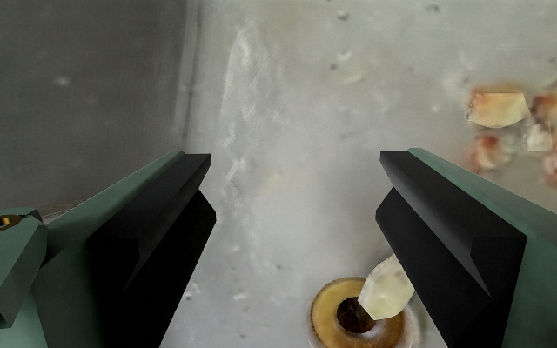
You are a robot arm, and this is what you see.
What is the distance between the camera and the point at (388, 220)? Measure in centimetres.
Answer:
9.0 cm
Is the food scrap near (496, 106) or the point at (338, 282) the nearer one?
Answer:
The food scrap near (496, 106)
How far is it from the point at (205, 72) over to the food scrap near (496, 106)? Measure in centimetres.
Answer:
15.0 cm
